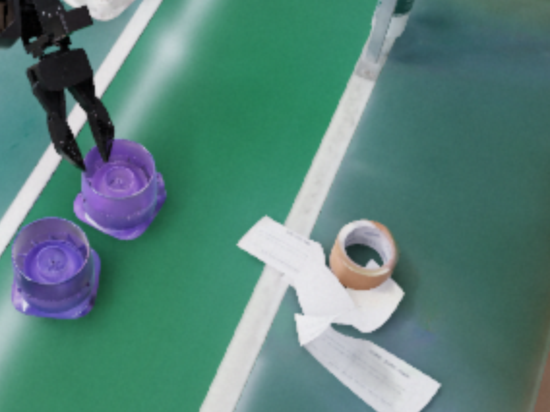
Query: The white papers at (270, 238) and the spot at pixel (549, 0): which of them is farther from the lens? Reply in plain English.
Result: Checking the white papers at (270, 238) against the spot at pixel (549, 0), the farther from the camera turns out to be the spot at pixel (549, 0).
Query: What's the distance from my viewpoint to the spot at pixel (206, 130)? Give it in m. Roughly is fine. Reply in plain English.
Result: Measured from the camera, the spot at pixel (206, 130) is 1.6m away.
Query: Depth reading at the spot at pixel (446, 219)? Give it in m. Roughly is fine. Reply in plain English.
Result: The distance from the camera to the spot at pixel (446, 219) is 1.5m.
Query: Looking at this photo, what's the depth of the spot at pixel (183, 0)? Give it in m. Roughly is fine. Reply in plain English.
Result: The estimated depth of the spot at pixel (183, 0) from the camera is 1.7m.
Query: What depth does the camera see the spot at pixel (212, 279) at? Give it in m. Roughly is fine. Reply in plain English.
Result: From where the picture was taken, the spot at pixel (212, 279) is about 1.4m away.
